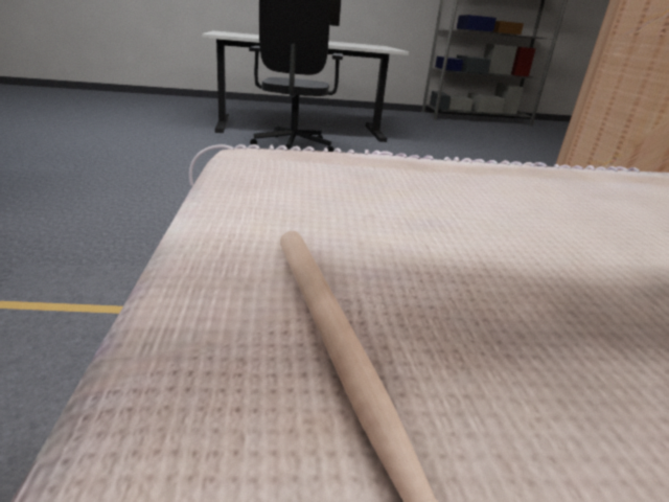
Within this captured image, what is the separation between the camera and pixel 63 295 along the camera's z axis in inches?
60.48

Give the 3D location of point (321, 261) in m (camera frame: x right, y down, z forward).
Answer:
(-0.010, 0.008, 0.335)

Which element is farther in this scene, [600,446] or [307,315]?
[307,315]

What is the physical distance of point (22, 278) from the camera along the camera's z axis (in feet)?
5.266

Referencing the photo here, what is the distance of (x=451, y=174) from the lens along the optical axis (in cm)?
57.4

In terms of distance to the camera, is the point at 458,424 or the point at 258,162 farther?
the point at 258,162

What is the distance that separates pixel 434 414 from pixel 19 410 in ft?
4.070

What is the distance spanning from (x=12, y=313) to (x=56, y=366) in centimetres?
34.0

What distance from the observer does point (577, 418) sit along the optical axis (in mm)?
216

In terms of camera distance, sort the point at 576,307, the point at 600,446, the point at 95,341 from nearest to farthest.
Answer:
1. the point at 600,446
2. the point at 576,307
3. the point at 95,341

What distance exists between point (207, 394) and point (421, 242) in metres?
0.231

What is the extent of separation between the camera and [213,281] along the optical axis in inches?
11.71

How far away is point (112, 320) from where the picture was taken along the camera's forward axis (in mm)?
1438

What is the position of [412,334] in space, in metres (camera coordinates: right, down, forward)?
(0.045, 0.048, 0.263)

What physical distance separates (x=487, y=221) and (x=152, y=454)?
1.187 feet

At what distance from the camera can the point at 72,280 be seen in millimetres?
1620

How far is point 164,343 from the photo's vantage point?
238 mm
